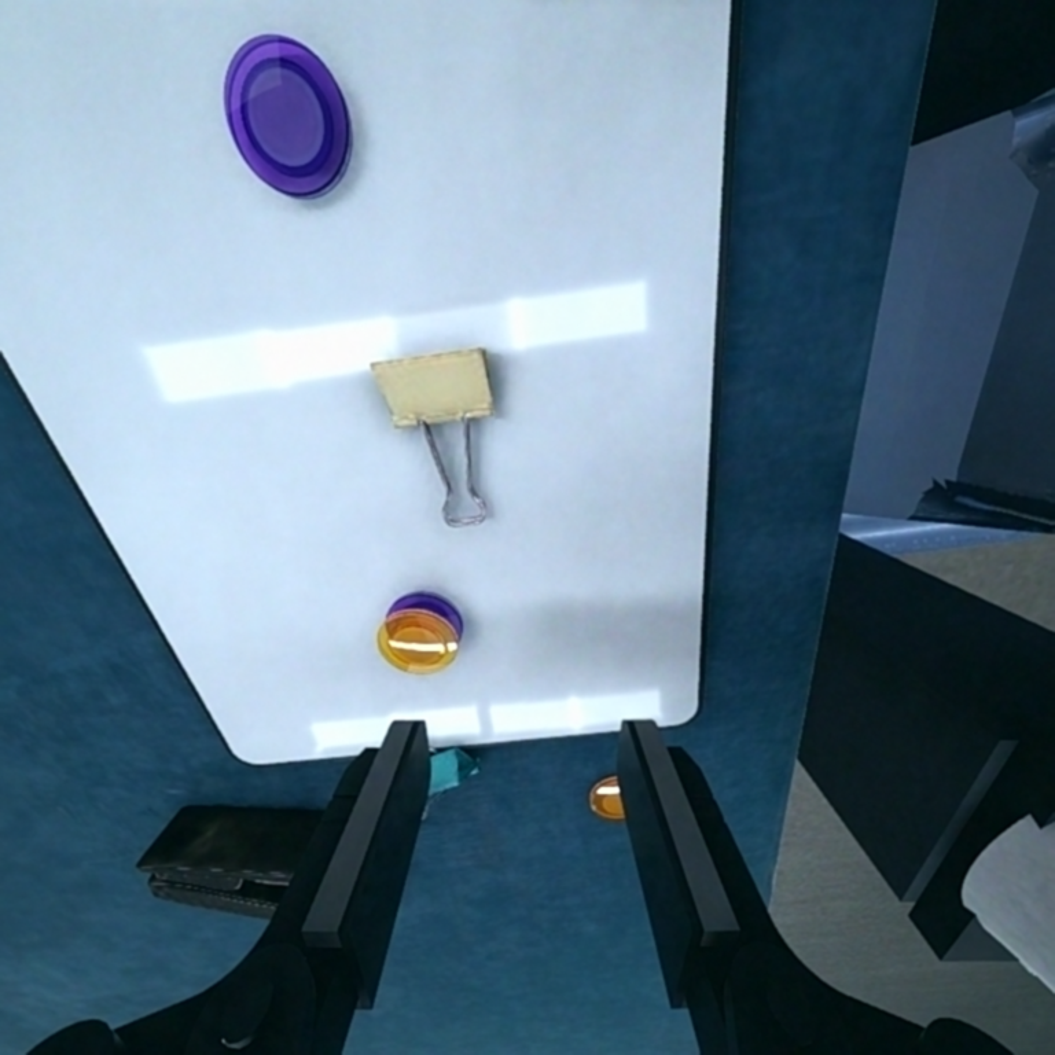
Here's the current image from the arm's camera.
the purple disc at pixel (291,109) camera range: 90 millimetres
the yellow binder clip at pixel (410,386) z distance from camera: 108 millimetres
the purple disc at pixel (291,109) measured width: 30 millimetres
grip width for the orange disc at pixel (407,642): 31 millimetres
true distance the teal binder clip at pixel (449,776) to the orange disc at pixel (407,642): 75 millimetres
